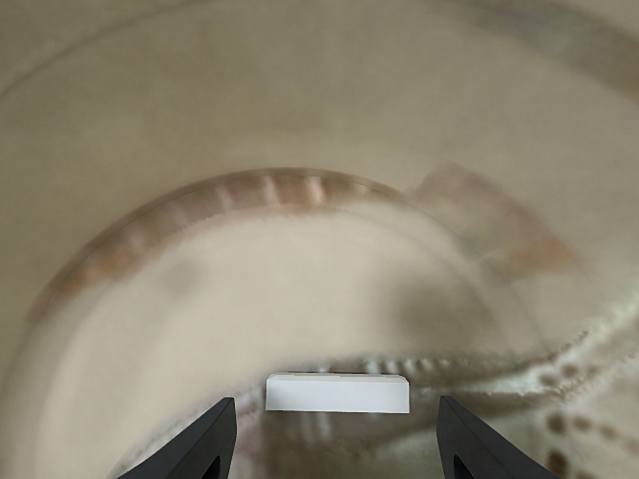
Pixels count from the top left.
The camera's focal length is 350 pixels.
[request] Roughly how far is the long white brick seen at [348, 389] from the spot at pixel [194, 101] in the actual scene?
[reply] 10.1 cm.
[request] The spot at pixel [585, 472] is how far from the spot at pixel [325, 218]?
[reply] 11.9 cm.
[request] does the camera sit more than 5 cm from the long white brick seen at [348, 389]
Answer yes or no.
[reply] Yes.
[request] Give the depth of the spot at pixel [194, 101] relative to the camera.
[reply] 9.1 cm.
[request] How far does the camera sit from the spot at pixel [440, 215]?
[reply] 12.3 cm.
